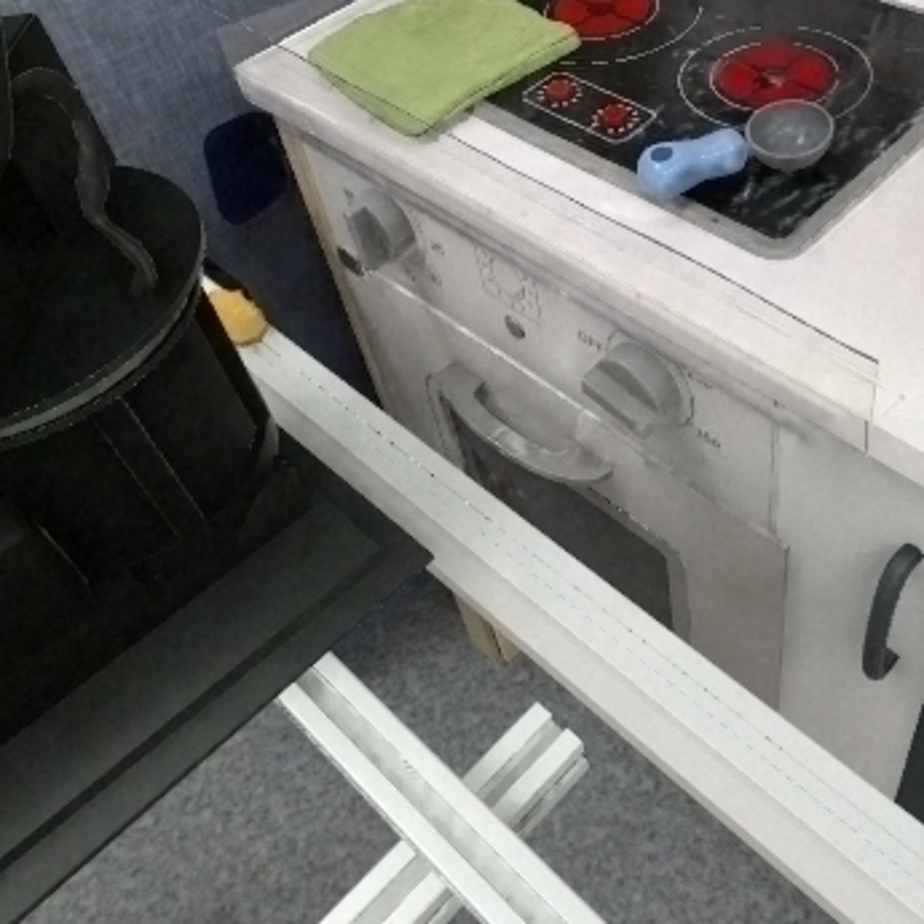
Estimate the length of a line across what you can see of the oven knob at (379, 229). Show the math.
True size ~ 3.9 cm
Edge pixels: (361, 193), (395, 262)
Size in the image = sqrt((395 - 361)**2 + (262 - 193)**2) = 77 px
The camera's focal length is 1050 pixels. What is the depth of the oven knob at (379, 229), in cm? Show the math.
Distance from the camera = focal length * true size / size in the image = 1050 * 3.9 / 77 = 53.2 cm
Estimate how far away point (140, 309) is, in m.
0.264
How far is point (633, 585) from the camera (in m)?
0.632
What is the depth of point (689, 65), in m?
0.513
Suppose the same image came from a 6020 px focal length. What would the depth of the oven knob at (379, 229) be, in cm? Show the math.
Distance from the camera = focal length * true size / size in the image = 6020 * 3.9 / 77 = 304.9 cm
